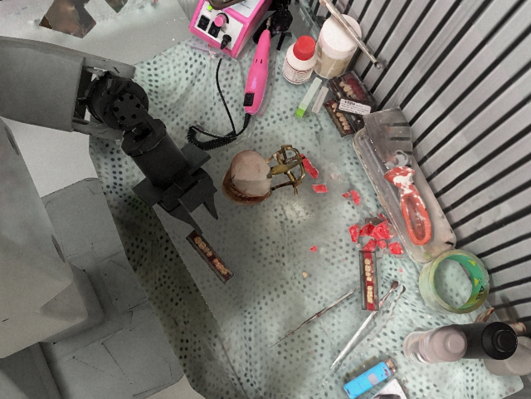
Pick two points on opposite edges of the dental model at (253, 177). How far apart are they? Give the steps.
Actual span: about 12.5 cm
Edges: (221, 182), (305, 169)
Span in the image = sqrt((305 - 221)^2 + (182 - 169)^2) = 85 px
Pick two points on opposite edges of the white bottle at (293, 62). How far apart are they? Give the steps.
Actual span: about 4.3 cm
Edges: (284, 59), (312, 69)
Span in the image = sqrt((312 - 284)^2 + (69 - 59)^2) = 30 px
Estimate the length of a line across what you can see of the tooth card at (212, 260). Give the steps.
Actual span: about 8.6 cm
Edges: (190, 233), (228, 279)
Span in the image = sqrt((228 - 190)^2 + (279 - 233)^2) = 60 px
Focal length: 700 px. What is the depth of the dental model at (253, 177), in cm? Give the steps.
Distance = focal length * actual span / span in the image = 700 * 12.5 / 85 = 102.9 cm
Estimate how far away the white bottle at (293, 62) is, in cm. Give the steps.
Distance = focal length * actual span / span in the image = 700 * 4.3 / 30 = 100.3 cm
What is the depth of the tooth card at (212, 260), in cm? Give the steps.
Distance = focal length * actual span / span in the image = 700 * 8.6 / 60 = 100.3 cm
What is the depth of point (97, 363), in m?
1.508
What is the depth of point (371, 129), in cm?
100.8
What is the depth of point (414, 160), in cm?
101.6
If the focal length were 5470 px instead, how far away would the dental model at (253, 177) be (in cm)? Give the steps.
Distance = focal length * actual span / span in the image = 5470 * 12.5 / 85 = 804.4 cm
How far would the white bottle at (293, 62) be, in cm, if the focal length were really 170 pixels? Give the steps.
Distance = focal length * actual span / span in the image = 170 * 4.3 / 30 = 24.4 cm
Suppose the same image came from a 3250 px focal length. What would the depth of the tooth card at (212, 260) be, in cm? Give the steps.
Distance = focal length * actual span / span in the image = 3250 * 8.6 / 60 = 465.8 cm
